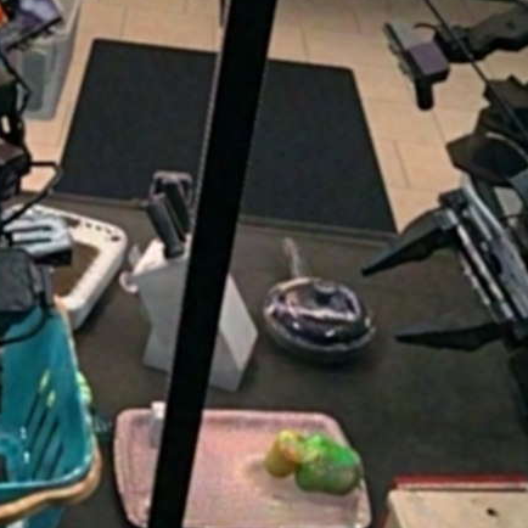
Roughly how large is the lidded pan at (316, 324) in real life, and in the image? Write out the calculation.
True span ≈ 11.4 cm
Edge pixels: (266, 312), (371, 312)
Span in the image = 371 − 266 = 105 px
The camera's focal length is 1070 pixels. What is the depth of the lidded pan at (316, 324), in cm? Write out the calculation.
Distance = focal length × true span / span in the image = 1070 × 11.4 / 105 = 116.2 cm
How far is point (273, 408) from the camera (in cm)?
105.8
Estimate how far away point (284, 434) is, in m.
0.95
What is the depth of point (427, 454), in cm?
102.2
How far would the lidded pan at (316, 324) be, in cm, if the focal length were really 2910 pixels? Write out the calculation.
Distance = focal length × true span / span in the image = 2910 × 11.4 / 105 = 315.9 cm
